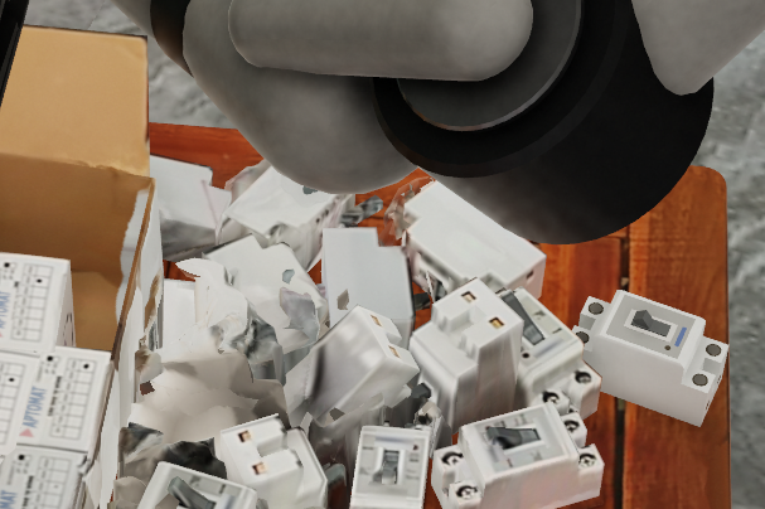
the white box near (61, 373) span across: 0.03 m.
